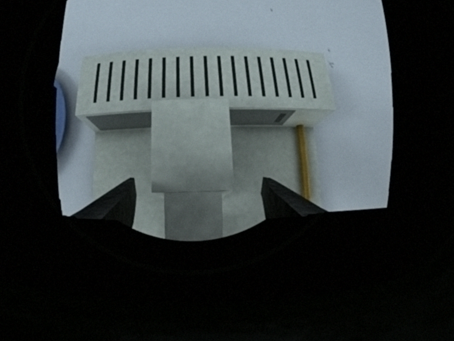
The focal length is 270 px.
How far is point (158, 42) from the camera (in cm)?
33.4
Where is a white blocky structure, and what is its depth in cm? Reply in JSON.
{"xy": [198, 165], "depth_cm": 13.3}
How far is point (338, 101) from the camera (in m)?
0.32
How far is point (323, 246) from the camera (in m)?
0.02
